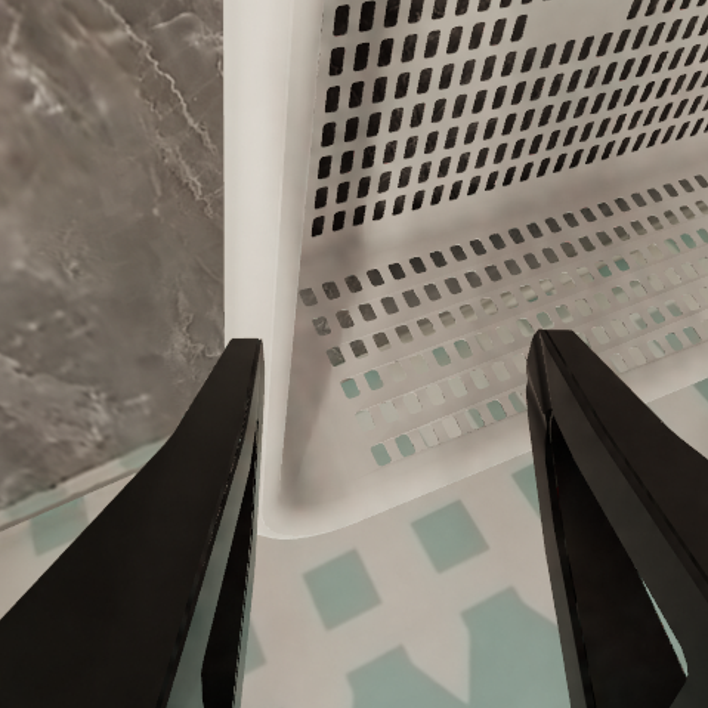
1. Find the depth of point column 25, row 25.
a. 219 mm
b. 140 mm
a
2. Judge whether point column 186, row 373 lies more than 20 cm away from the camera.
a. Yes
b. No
a
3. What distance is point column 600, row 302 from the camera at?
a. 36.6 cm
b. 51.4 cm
b
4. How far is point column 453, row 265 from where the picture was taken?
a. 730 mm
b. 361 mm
b
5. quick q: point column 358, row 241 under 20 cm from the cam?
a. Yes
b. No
b
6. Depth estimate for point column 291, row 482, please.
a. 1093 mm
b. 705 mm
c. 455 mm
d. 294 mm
d
